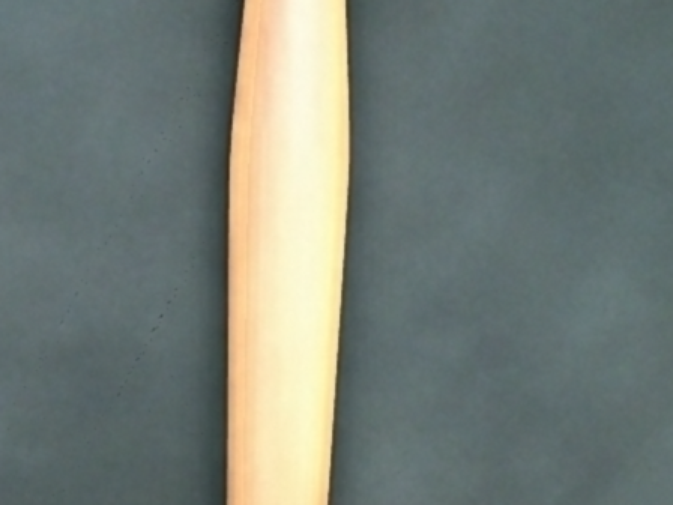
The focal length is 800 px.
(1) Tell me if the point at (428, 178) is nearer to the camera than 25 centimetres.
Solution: Yes
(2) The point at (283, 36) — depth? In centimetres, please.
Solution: The depth is 9.5 centimetres.
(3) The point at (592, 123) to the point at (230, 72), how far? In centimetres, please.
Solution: roughly 4.9 centimetres
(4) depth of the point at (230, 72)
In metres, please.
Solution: Looks like 0.109 metres.
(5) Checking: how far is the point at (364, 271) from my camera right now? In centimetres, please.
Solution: Its depth is about 11.8 centimetres.
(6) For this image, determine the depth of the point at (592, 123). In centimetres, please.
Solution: Around 11.6 centimetres.
